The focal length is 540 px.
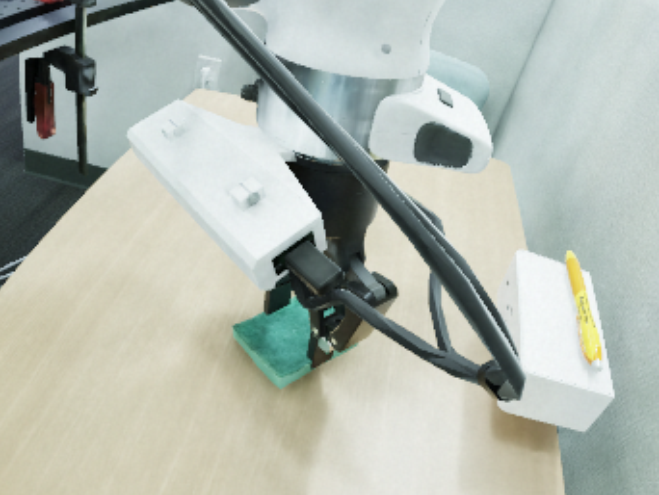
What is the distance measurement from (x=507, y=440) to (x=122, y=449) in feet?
0.903

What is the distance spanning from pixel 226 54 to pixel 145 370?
4.020ft

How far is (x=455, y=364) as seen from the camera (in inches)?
6.45

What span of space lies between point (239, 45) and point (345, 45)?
13.6cm

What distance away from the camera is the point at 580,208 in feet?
2.214

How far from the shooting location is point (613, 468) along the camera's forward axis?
16.28 inches

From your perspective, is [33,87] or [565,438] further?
[33,87]

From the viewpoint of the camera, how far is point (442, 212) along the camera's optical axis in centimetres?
60.7

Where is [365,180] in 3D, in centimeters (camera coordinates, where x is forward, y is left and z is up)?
(10.4, -0.7, 1.3)

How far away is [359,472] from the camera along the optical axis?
0.331 meters

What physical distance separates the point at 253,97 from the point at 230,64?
1236 millimetres

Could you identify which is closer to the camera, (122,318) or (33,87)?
(122,318)

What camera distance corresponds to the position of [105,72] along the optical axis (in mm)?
1498

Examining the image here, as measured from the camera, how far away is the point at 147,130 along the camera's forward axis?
279 mm

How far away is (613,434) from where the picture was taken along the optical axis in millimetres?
435

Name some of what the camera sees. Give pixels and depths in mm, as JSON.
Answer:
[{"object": "green sponge", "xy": [276, 338], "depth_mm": 399}, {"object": "yellow pen", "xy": [584, 326], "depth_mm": 344}]

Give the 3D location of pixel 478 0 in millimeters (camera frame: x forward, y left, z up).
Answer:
(1138, -330, 584)

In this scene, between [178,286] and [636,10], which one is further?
[636,10]
